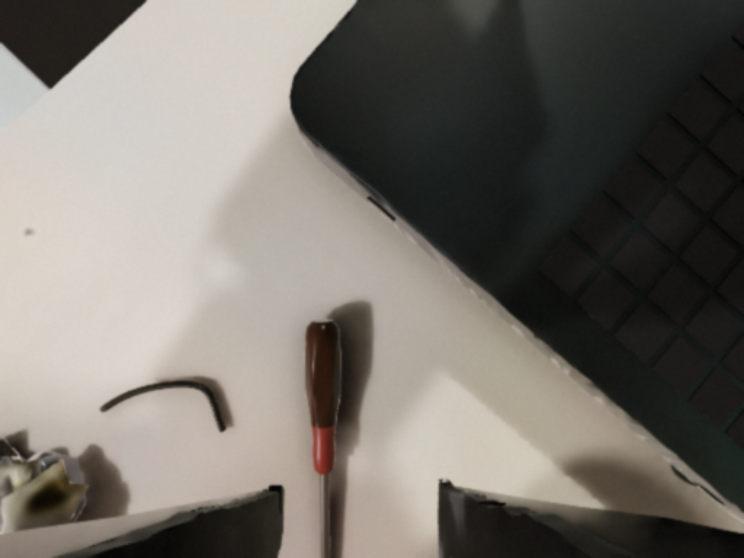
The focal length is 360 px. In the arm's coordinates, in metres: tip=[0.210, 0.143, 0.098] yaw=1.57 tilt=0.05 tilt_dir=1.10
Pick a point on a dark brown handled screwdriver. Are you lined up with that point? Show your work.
Dark brown handled screwdriver: at (329, 359)
Going straight down, the gripper lands at: (356, 393)
Error right in the picture ≈ -0.011 m
Error up in the picture ≈ 0.017 m
Picture right, in the arm's axes = (cos(yaw), sin(yaw)) = (cos(1.57), sin(1.57)) = (0.001, 1.000)
Picture up, in the arm's axes = (-sin(yaw), cos(yaw)) = (-1.000, 0.001)
Move = error right × picture right + error up × picture up = -0.011 × (0.001, 1.000) + 0.017 × (-1.000, 0.001) = (-0.017, -0.011) m
New position = tip + move = (0.210, 0.143) + (-0.017, -0.011) = (0.193, 0.132) m
Length of the move = √((-0.017)² + (-0.011)²) = 0.02025 m
Lined up (within 0.02 m)? 0.02025 ≥ 0.02, so no
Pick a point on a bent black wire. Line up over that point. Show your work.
Bent black wire: at (191, 384)
Going straight down, the gripper lands at: (356, 393)
Error right in the picture ≈ -0.068 m
Error up in the picture ≈ 0.006 m
Picture right, in the arm's axes = (cos(yaw), sin(yaw)) = (cos(1.57), sin(1.57)) = (0.001, 1.000)
Picture up, in the arm's axes = (-sin(yaw), cos(yaw)) = (-1.000, 0.001)
Move = error right × picture right + error up × picture up = -0.068 × (0.001, 1.000) + 0.006 × (-1.000, 0.001) = (-0.006, -0.068) m
New position = tip + move = (0.210, 0.143) + (-0.006, -0.068) = (0.204, 0.075) m
Length of the move = √((-0.006)² + (-0.068)²) = 0.068 m
Lined up before moving (within 0.02 m)? 0.068 ≥ 0.02, so no
